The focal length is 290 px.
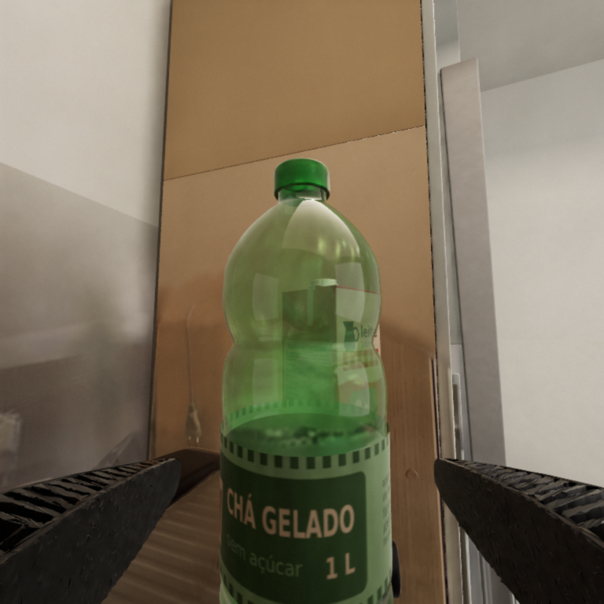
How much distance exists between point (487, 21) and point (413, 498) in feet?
5.936

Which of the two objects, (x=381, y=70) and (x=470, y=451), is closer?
(x=381, y=70)

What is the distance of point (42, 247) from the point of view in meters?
0.393

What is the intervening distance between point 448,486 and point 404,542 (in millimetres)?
329

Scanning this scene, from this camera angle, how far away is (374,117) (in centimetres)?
39.9

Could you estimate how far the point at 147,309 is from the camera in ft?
1.790

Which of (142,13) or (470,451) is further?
(470,451)

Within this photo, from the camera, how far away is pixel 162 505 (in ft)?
0.315

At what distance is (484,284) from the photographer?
83.6 centimetres

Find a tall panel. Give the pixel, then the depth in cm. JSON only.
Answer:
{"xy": [438, 224], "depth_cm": 35.8}

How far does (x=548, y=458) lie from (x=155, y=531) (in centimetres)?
176.8

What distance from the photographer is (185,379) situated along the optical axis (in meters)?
0.459

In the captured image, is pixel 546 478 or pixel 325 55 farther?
pixel 325 55

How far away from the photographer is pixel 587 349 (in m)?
1.339

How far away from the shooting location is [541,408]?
1383 millimetres

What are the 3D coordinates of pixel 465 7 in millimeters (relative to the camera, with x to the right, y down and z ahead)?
(664, -1198, 1192)

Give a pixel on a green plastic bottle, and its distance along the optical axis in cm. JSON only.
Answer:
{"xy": [307, 517], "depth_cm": 10.5}

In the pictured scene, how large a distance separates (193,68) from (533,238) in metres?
1.643

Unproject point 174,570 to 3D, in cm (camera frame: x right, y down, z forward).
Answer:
(-8.6, 18.2, 19.9)
